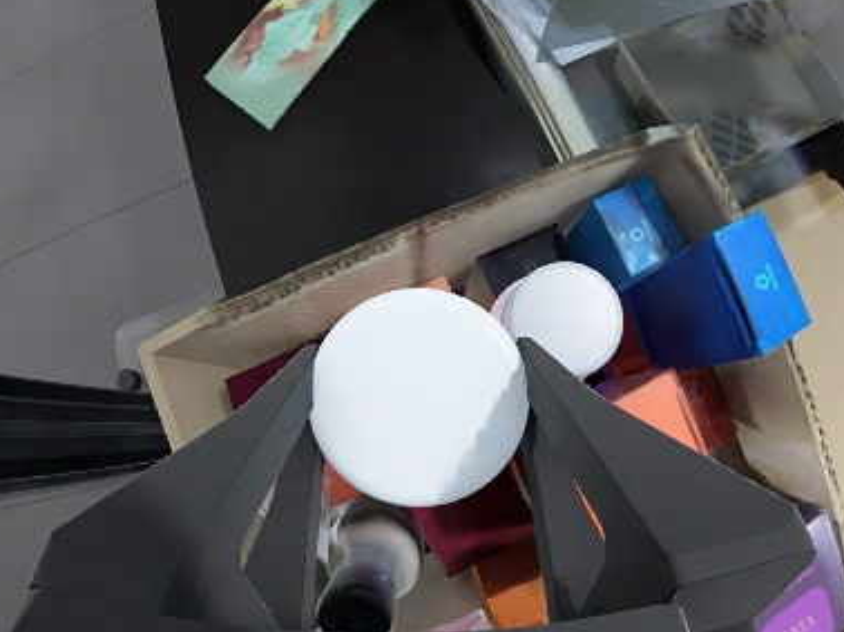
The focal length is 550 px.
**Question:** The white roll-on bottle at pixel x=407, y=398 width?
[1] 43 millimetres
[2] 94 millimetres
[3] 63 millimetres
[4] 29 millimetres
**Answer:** 1

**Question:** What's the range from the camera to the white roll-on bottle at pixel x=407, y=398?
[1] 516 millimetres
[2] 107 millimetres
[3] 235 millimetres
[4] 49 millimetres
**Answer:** 2

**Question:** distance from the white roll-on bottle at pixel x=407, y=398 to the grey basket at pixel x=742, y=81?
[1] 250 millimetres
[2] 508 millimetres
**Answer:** 2

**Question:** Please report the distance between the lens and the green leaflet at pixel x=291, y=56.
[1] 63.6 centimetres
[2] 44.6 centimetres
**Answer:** 2

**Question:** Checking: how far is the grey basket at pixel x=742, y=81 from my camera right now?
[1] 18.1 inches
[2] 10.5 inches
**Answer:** 1

